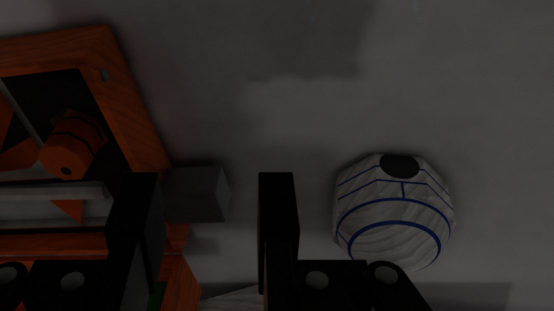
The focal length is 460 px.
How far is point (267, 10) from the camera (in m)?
0.129
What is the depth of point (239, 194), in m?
0.184
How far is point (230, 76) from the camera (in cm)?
14.6
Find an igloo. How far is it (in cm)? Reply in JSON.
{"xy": [391, 190], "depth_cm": 14.6}
